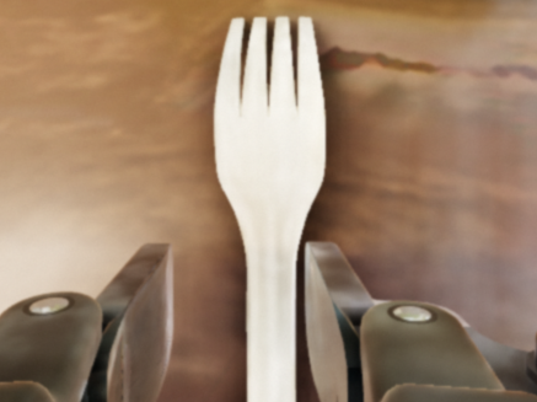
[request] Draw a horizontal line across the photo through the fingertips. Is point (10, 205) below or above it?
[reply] Above
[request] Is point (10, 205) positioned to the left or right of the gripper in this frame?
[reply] Left
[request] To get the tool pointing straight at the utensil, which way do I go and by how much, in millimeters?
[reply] Right: 6 mm / up: 17 mm
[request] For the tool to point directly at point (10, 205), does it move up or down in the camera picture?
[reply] Up
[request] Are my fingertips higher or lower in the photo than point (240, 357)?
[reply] Higher
